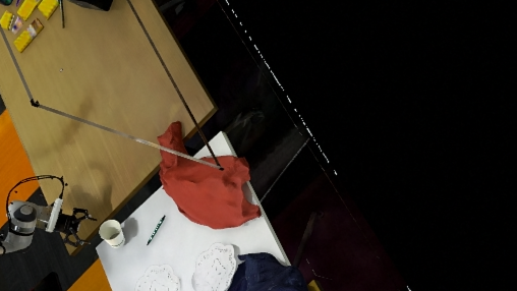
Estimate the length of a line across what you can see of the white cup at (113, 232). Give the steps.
Physical span ≈ 12.1 cm
Endpoints: (103, 222), (124, 243)
Apparent span = √((124 − 103)² + (243 − 222)²) = 30 px
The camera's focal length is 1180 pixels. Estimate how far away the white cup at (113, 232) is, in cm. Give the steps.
Depth = focal length × physical span / apparent span = 1180 × 12.1 / 30 = 475.9 cm
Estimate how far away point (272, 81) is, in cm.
542.1
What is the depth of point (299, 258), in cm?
495.6
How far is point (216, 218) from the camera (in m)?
4.404
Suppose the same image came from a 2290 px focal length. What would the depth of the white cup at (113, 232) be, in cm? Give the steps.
Depth = focal length × physical span / apparent span = 2290 × 12.1 / 30 = 923.6 cm
